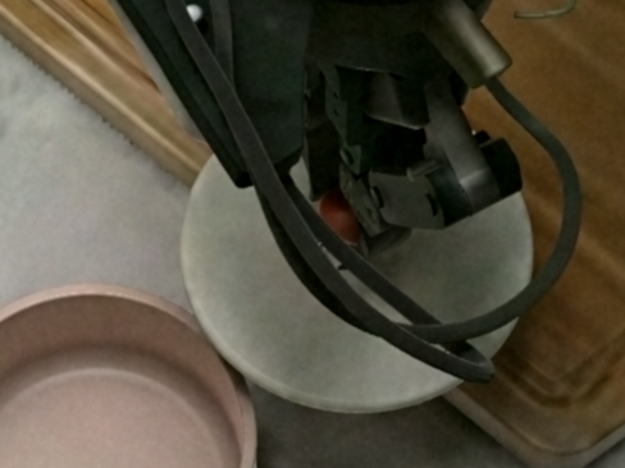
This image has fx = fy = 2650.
distance from camera to the pink pot near (x=74, y=386)?
[a] 62 cm
[b] 91 cm
[c] 42 cm

[b]

I want to know how far the pink pot near (x=74, y=386) is from the surface at (x=319, y=163).
[a] 14 cm
[b] 8 cm

[a]

the depth at the surface at (x=359, y=104)?
[a] 73 cm
[b] 37 cm
[c] 273 cm
[d] 141 cm

[a]

What's the depth to the surface at (x=520, y=226)?
[a] 28 cm
[b] 85 cm
[c] 49 cm

[b]

is the surface at (x=585, y=458) closer than 48 cm to the camera
[a] Yes
[b] No

[b]

Along the viewing direction, how far away is the surface at (x=319, y=163)?
[a] 41 cm
[b] 82 cm

[b]

The surface at (x=68, y=458) — depth?
[a] 40 cm
[b] 135 cm
[c] 90 cm
[d] 60 cm

[c]

What depth does the camera see the surface at (x=615, y=253) at?
[a] 92 cm
[b] 43 cm

[a]

